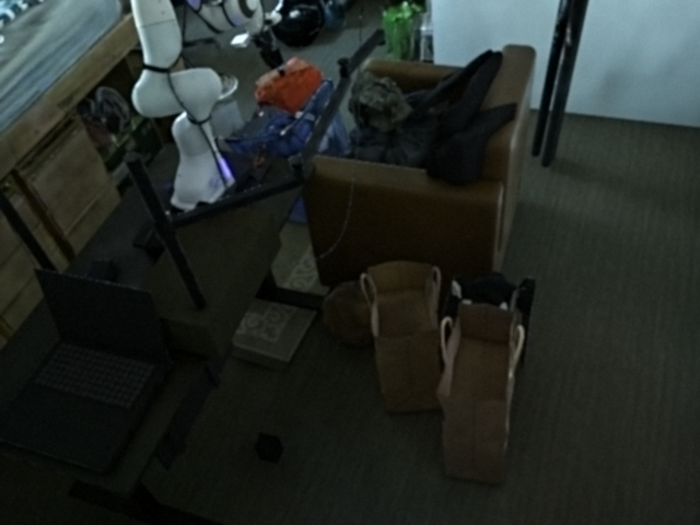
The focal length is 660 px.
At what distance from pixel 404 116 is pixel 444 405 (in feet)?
3.44

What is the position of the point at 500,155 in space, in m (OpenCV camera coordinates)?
(0.473, -0.335, 2.061)

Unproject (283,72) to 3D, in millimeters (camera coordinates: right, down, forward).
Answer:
(-242, -695, 2401)

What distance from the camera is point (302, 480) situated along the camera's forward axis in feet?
7.30

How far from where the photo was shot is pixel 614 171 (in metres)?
3.05

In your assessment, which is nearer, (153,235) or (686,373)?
(153,235)

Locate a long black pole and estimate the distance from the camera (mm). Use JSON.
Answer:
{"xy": [572, 30], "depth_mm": 2418}

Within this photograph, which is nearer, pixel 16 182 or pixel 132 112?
pixel 16 182

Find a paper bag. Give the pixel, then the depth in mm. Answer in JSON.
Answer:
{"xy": [470, 359], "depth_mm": 2028}

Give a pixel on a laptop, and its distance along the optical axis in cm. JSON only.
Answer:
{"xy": [102, 397], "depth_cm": 166.8}

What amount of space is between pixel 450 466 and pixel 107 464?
1078mm

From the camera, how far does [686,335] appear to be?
241.4 centimetres

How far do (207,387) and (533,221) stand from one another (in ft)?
5.38

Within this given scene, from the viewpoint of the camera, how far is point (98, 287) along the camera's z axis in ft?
5.40

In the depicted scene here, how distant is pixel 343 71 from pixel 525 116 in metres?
0.91

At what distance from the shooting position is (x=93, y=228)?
2869mm

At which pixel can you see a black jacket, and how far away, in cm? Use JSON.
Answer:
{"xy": [464, 146], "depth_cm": 198.7}

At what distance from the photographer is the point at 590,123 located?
3311 millimetres

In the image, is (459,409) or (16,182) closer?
(459,409)

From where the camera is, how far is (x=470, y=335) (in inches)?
82.68

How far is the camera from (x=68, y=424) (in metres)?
1.63
